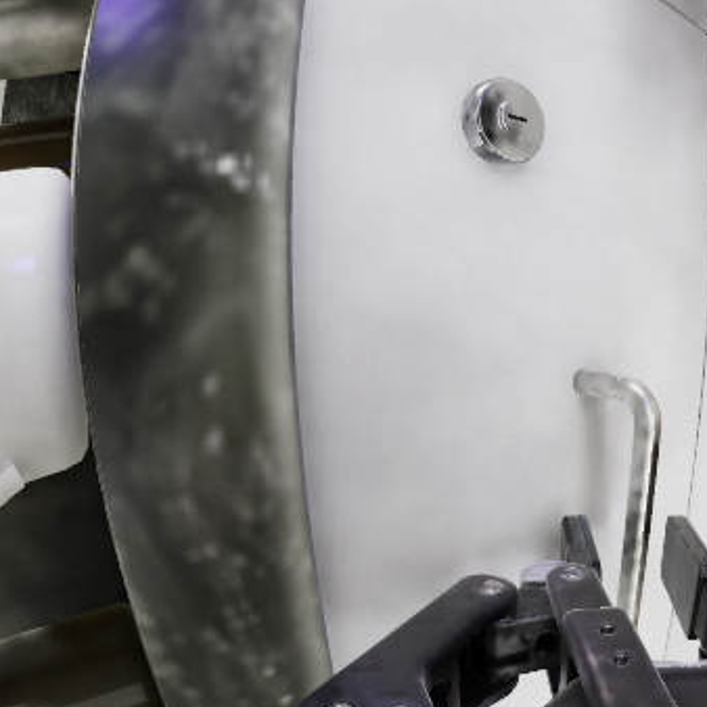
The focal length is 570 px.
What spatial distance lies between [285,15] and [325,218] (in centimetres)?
4.5

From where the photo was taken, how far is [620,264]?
0.534 feet

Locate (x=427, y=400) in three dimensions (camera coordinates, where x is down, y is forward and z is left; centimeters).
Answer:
(1.1, 13.4, -1.8)

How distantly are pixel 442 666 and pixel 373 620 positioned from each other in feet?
0.144

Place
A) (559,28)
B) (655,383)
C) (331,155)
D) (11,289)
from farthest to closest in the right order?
(655,383) → (559,28) → (331,155) → (11,289)

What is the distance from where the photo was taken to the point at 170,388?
0.100 meters

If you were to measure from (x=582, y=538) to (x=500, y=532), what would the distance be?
25mm

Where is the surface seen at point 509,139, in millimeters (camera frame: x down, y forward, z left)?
(-55, 132, -34)

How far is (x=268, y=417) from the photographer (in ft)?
0.357

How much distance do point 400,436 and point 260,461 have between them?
0.037m

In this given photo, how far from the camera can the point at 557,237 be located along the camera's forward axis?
15.0cm

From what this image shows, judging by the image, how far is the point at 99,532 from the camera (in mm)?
238

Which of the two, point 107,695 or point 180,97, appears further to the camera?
point 107,695

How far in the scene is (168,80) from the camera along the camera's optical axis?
0.095m

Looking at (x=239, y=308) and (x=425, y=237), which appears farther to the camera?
(x=425, y=237)

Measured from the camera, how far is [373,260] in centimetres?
12.5

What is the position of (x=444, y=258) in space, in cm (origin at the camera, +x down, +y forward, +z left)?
(-2.3, 13.4, -2.0)

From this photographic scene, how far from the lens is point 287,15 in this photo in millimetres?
103

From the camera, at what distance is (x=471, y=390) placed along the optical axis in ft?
0.459

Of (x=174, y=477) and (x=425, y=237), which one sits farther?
(x=425, y=237)

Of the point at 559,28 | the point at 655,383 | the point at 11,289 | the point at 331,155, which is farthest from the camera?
the point at 655,383

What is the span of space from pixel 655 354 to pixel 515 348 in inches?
2.62

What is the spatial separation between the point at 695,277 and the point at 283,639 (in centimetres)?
18.4
